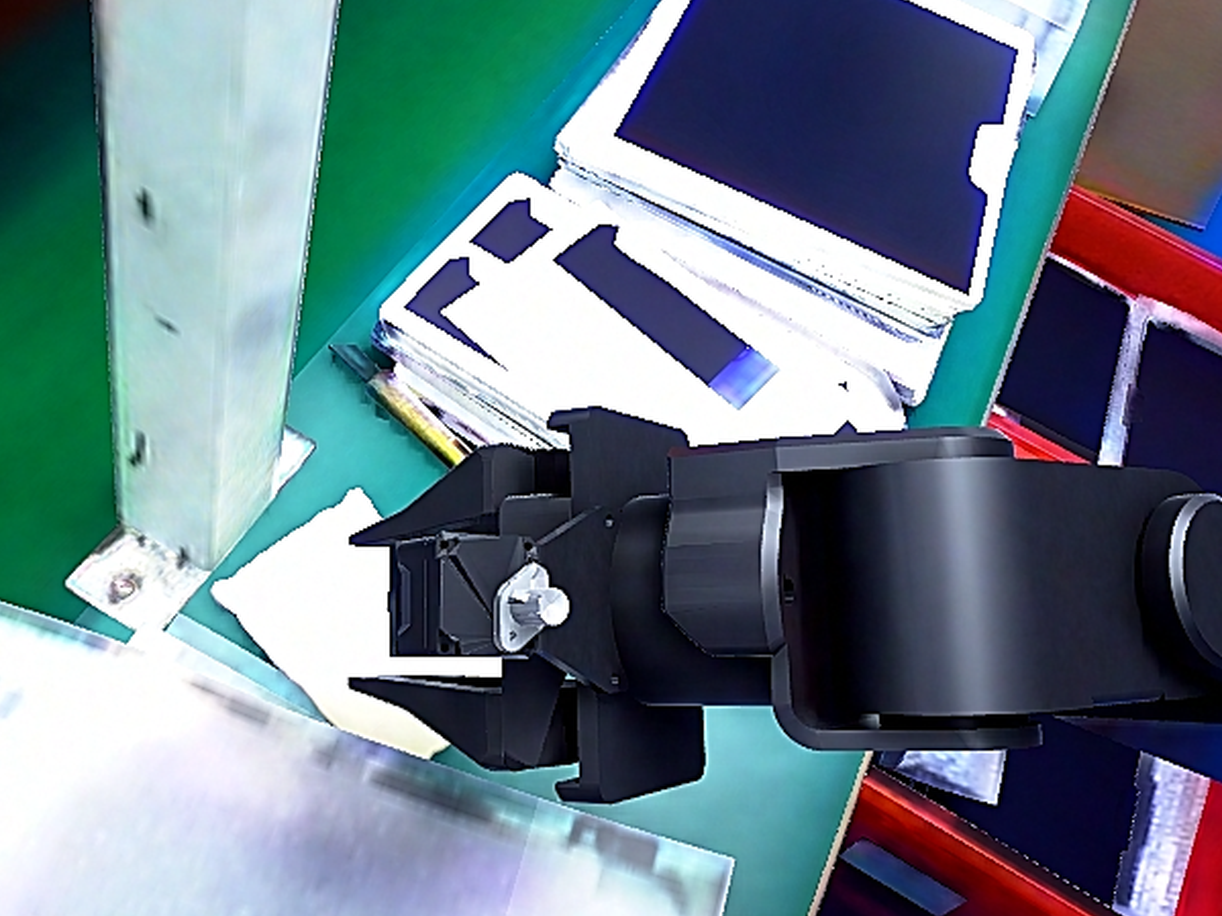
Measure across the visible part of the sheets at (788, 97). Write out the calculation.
Actual size ≈ 21.7 cm
Edges: (643, 25), (999, 203)
Apparent size = sqrt((999 - 643)^2 + (203 - 25)^2) = 398 px
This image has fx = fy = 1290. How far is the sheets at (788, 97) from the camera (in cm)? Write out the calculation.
Distance = focal length * actual size / apparent size = 1290 * 21.7 / 398 = 70.3 cm
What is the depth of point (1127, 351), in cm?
160.7
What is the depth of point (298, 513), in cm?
54.7
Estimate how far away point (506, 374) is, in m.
0.568
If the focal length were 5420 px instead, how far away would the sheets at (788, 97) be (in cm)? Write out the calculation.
Distance = focal length * actual size / apparent size = 5420 * 21.7 / 398 = 295.5 cm
